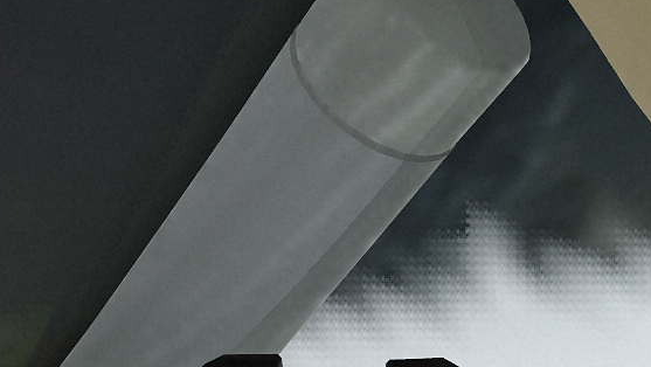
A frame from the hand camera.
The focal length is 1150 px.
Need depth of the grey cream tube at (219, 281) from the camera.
20.5 cm.

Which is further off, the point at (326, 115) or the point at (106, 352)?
The point at (106, 352).

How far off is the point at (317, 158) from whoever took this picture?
18.3 cm.

